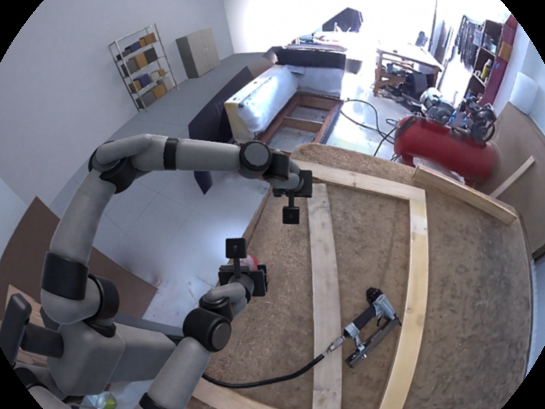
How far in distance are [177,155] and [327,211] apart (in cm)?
55.8

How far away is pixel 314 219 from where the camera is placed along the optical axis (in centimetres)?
73.6

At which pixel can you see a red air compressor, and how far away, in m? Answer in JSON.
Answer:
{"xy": [443, 149], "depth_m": 1.228}

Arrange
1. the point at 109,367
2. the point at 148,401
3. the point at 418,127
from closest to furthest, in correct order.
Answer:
1. the point at 148,401
2. the point at 109,367
3. the point at 418,127

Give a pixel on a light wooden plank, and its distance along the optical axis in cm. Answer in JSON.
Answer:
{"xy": [321, 243], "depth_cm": 67.9}

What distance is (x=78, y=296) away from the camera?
209 mm

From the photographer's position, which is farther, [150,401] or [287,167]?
[287,167]

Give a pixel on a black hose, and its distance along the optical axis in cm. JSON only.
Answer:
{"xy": [293, 376], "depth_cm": 42.4}

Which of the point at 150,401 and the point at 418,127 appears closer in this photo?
the point at 150,401

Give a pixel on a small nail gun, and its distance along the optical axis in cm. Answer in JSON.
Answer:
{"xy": [351, 329], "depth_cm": 47.3}

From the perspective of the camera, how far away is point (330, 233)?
0.695 m

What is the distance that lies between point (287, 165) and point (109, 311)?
477 millimetres

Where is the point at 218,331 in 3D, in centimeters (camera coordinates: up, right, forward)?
(-19.1, -8.0, 27.0)

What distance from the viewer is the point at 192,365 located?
22.4cm

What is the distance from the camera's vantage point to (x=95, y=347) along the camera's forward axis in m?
0.228

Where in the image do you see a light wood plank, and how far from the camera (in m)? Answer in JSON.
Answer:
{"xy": [478, 202], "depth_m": 0.653}

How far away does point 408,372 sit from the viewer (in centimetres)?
38.5

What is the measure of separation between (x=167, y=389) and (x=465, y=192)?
1.172 meters

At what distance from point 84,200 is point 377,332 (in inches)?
29.19

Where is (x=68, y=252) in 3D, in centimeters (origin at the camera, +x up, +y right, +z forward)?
(-7.4, -31.5, 21.2)

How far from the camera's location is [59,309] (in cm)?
17.0

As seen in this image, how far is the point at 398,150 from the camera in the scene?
1.493 meters
